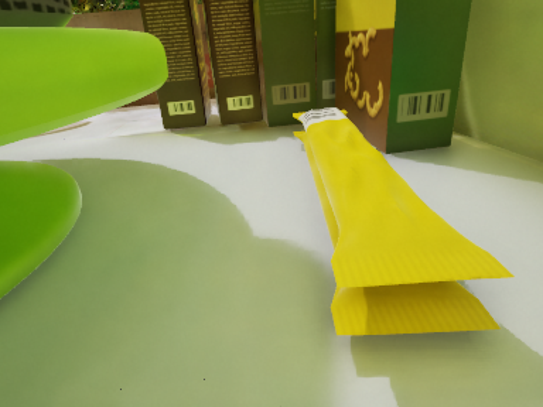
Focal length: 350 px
Range to the dark brown box at (238,14) in meters? Answer in JSON. -> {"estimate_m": 0.262}
Is pixel (229,98) further away from the camera than the yellow wrapped wafer at (359,192)? Answer in JSON. -> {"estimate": true}
I'd like the distance from the camera to pixel (437,57). Use meters. Answer in JSON. -> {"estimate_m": 0.178}
